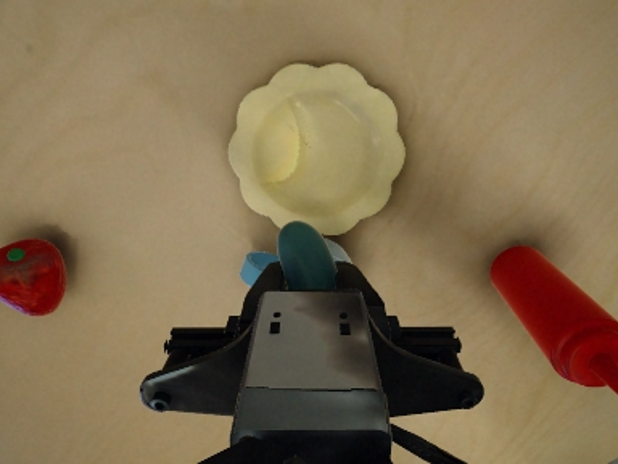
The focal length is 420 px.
Input: Estimate how much forward motion is left before the fingertips draw even with the cream plate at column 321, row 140. Measure in inches. Roughly is fine.
Output: 3 inches.
Input: In the left-right direction, how far is the red strawberry from the fingers? Measure in inches. Roughly is fine.
Output: 6 inches to the left.
Input: What vertical offset, in the gripper frame, lies between the cream plate and the gripper's approach axis? Measure in inches. Roughly is fine.
Output: 2 inches up.
Input: in my own camera frame should I move up or down so I'm pointing straight at the red strawberry
Output: Down.
